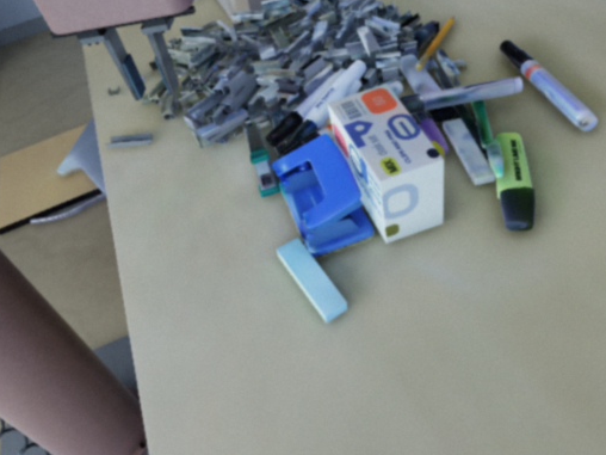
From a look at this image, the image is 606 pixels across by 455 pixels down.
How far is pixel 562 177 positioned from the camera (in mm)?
412

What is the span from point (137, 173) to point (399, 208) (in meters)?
0.28

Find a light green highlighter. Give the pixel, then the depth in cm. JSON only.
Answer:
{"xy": [519, 177], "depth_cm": 39.8}

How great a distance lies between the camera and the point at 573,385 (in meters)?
0.30

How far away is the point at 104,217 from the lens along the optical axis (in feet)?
5.48

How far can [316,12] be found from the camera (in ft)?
2.12

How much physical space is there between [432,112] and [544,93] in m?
0.10

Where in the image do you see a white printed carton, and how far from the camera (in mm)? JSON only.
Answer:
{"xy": [402, 154], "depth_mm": 362}

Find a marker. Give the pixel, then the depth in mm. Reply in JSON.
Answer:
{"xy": [573, 108], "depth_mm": 442}

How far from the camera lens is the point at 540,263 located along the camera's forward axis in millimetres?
362

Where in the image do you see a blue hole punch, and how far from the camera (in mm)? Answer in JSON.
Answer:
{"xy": [309, 183], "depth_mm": 445}

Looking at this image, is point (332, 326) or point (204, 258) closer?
point (332, 326)

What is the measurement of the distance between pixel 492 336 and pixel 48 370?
2.482 feet

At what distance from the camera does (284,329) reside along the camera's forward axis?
365mm

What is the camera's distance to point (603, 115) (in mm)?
452

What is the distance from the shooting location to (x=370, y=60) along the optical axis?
0.54 metres

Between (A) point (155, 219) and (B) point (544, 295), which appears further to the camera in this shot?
(A) point (155, 219)

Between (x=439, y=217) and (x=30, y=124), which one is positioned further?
(x=30, y=124)

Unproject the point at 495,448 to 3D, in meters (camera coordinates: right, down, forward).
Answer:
(0.105, 0.120, 0.288)

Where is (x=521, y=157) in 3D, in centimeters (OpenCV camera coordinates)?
(17.6, -5.7, 41.4)

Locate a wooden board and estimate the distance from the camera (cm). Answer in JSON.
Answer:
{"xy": [35, 185], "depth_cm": 182.5}

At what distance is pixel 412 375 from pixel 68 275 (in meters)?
1.42
